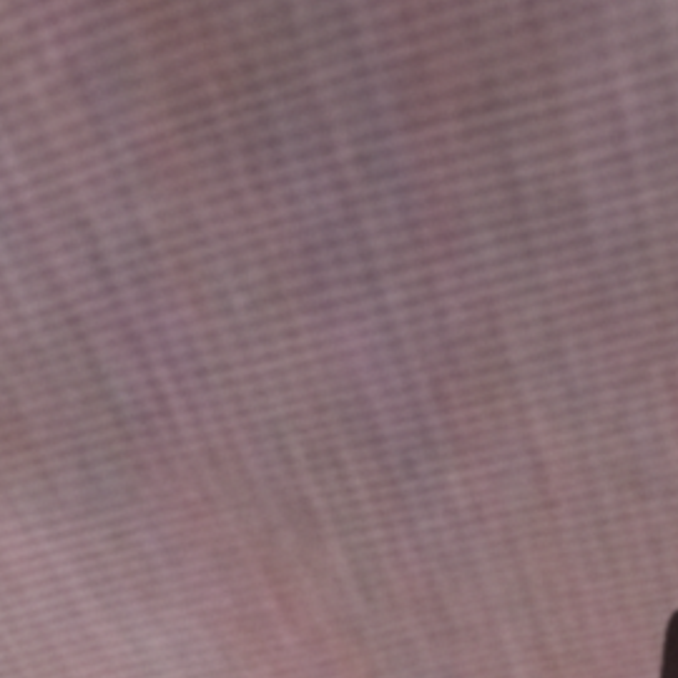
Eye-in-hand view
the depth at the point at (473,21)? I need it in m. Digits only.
0.20
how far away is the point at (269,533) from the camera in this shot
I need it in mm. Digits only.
248
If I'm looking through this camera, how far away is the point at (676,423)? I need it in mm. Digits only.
237
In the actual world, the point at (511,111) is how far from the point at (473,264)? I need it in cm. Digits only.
2
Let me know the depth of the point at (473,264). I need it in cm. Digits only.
22
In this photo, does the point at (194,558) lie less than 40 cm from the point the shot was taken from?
Yes.
